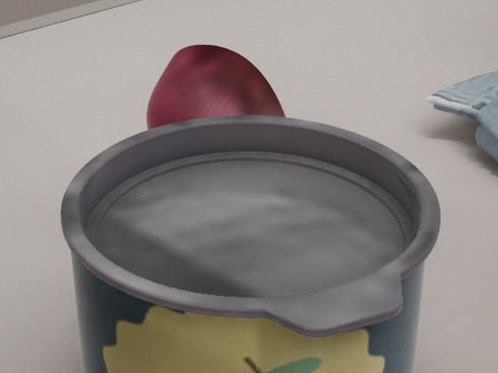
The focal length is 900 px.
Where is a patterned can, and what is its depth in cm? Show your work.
Location: (178, 240)
Opposite edges: (73, 284), (422, 284)
Size in the image = 422 - 73 = 349 px
Physical size ≈ 5.7 cm
Distance from the camera = focal length · physical size / size in the image = 900 · 5.7 / 349 = 14.7 cm
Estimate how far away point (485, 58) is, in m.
0.362
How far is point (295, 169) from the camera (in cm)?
18.4
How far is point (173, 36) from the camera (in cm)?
39.5
